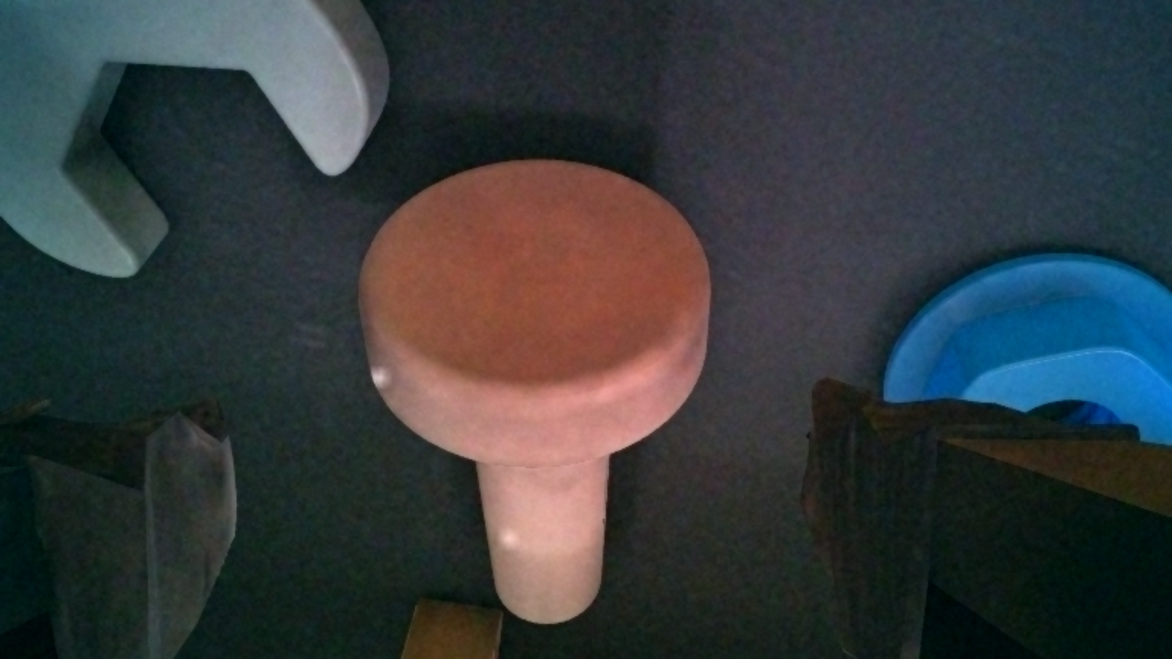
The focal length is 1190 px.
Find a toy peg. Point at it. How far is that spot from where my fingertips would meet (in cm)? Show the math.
Where the fingertips would meet: at (518, 427), depth ≈ 10.2 cm
Toy peg: at (548, 379), depth ≈ 10.3 cm
Forward = object depth − fingertip depth = 10.3 − 10.2 = 0.1 cm
Right of the fingertips ≈ 0.3 cm
Down from the fingertips ≈ -0.4 cm
Distance = √(forward² + right² + down²) = √(0.1² + 0.3² + (-0.4)²) = 0.5 cm
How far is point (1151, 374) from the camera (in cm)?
12.0
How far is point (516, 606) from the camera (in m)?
0.148
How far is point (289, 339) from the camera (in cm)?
14.5
